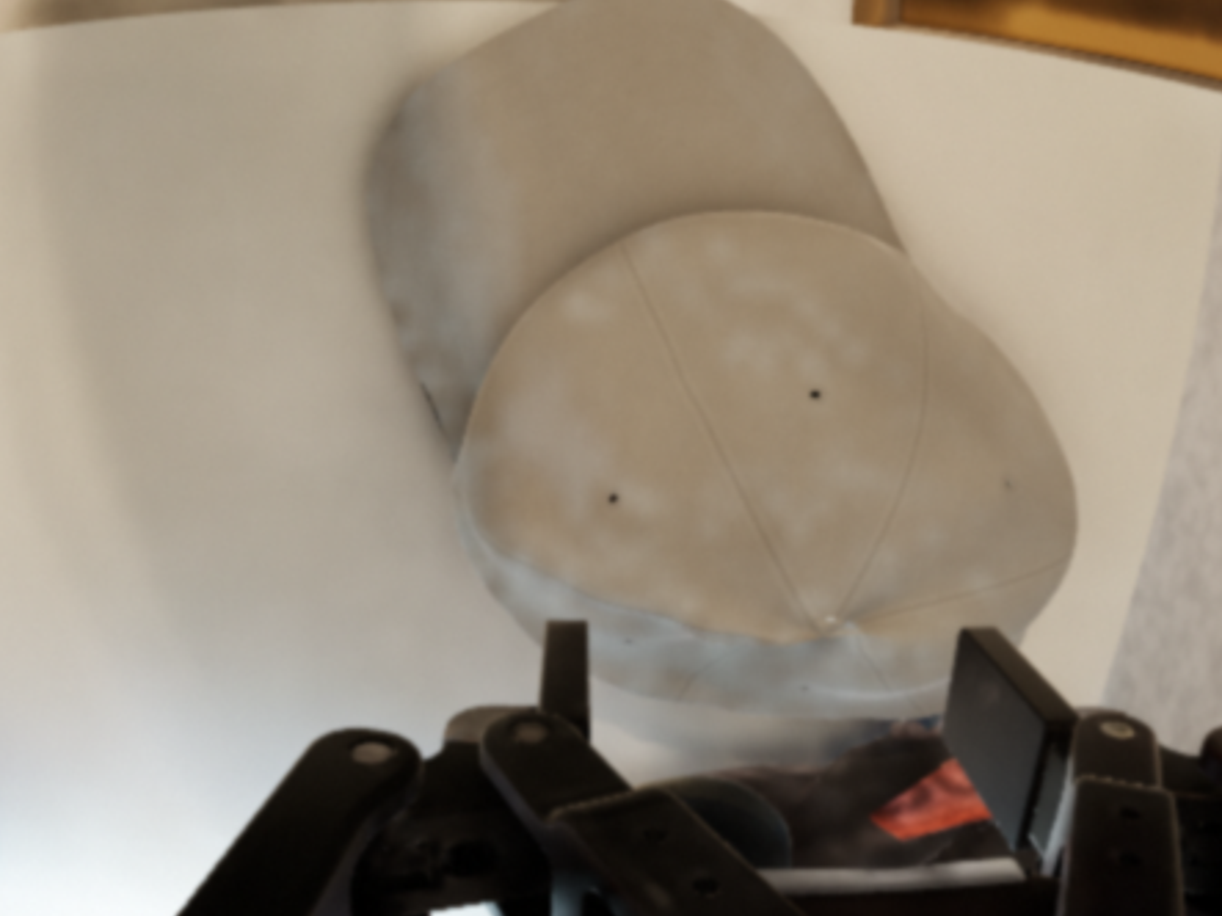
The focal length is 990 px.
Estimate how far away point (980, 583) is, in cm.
25.1
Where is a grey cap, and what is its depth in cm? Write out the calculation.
Location: (591, 164)
Opposite edges: (463, 550), (901, 243)
Size in the image = √((901 − 463)² + (550 − 243)²) = 535 px
True size ≈ 16.0 cm
Depth = focal length × true size / size in the image = 990 × 16.0 / 535 = 29.6 cm
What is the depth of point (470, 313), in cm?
30.5
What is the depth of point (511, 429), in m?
0.278
